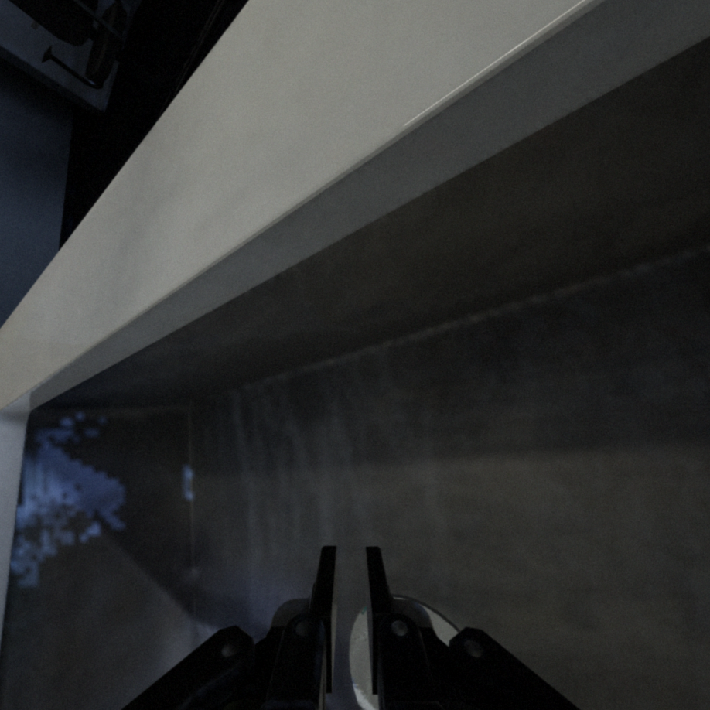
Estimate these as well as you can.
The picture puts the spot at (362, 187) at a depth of 6.3 cm.
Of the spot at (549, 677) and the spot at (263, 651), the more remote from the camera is the spot at (549, 677).
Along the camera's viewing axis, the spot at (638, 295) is 15.6 cm out.
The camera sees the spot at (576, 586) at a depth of 16.3 cm.
